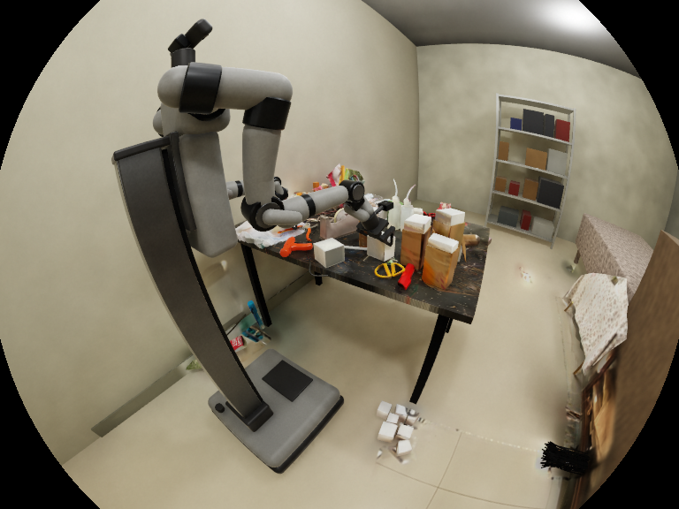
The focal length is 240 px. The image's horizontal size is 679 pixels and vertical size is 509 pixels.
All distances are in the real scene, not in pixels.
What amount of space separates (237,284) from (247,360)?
0.484 metres

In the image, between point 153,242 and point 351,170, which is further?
point 351,170

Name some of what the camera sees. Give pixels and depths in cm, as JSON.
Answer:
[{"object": "white block", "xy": [324, 254], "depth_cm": 81.8}]

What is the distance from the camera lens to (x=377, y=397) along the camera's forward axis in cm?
107.4

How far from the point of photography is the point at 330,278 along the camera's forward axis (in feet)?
6.709

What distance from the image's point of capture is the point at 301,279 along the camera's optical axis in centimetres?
191.4

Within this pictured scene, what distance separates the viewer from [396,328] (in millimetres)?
1500

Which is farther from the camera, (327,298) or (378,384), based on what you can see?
(327,298)

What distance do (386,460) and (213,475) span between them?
79.4 centimetres

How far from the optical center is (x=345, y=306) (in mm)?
1727

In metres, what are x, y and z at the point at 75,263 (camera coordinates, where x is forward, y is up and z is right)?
(0.578, -0.039, -1.123)

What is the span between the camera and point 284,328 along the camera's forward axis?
154.8 centimetres

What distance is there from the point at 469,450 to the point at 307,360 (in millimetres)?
1014

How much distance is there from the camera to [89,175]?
564 millimetres

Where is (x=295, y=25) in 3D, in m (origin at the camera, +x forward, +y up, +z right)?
(1.110, 1.588, -0.303)

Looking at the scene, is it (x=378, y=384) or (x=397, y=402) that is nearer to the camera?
(x=397, y=402)

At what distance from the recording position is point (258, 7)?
849mm

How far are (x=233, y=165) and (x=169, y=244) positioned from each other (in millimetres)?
920
